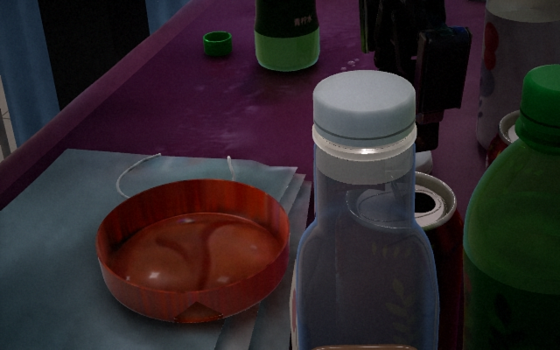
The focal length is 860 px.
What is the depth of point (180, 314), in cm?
50.0
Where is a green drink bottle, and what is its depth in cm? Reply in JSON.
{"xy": [295, 26], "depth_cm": 81.6}
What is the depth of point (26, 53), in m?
1.76
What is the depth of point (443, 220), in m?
0.41
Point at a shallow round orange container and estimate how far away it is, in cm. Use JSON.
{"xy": [205, 234], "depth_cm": 55.2}
